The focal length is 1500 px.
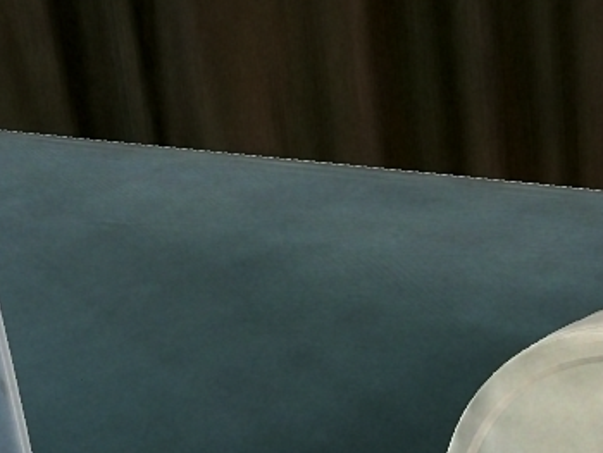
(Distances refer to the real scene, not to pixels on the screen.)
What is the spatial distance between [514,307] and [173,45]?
348 mm

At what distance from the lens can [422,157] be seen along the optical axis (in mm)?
704

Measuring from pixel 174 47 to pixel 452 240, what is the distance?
11.23 inches

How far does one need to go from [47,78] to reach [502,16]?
22.1 cm

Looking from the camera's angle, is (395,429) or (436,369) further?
(436,369)

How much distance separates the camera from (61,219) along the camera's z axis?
1.744 ft

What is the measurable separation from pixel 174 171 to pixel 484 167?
18.1 centimetres

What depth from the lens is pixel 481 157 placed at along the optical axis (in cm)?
69.7

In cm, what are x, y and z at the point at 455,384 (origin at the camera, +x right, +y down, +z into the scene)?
(3.7, 3.8, 35.7)

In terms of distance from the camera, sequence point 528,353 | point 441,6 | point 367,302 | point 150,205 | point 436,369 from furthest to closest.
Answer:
point 441,6, point 150,205, point 367,302, point 436,369, point 528,353

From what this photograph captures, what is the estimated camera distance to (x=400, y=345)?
385 mm

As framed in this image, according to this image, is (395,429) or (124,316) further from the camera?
(124,316)

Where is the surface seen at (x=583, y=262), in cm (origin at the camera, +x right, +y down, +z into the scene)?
(8.1, 1.0, 42.8)

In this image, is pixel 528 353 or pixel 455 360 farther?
pixel 455 360

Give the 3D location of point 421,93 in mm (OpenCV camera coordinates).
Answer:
(55, -61, 694)

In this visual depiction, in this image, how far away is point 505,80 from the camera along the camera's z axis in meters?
0.683

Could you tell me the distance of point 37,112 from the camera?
736 millimetres

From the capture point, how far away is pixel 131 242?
19.57 inches

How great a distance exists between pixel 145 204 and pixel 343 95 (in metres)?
0.187

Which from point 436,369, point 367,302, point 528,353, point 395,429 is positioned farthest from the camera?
point 367,302

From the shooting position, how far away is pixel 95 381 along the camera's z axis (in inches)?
15.20

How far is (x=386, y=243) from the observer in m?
0.465

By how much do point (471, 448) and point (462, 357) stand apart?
17.2 cm
